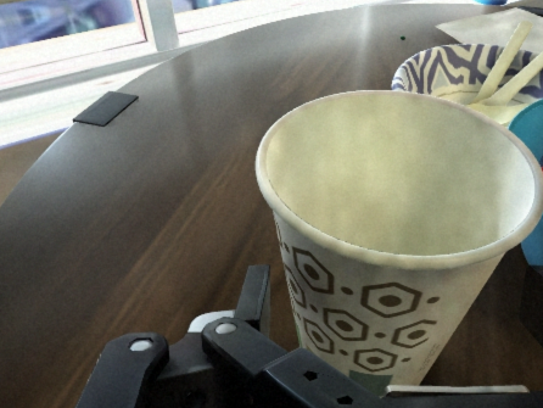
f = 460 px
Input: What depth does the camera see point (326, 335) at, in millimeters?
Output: roughly 159 mm
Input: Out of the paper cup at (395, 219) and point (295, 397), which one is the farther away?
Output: the paper cup at (395, 219)
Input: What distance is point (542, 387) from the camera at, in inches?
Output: roughly 7.8 in
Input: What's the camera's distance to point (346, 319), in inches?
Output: roughly 5.6 in
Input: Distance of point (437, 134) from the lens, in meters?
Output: roughly 0.173 m
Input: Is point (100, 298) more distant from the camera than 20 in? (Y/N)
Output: N
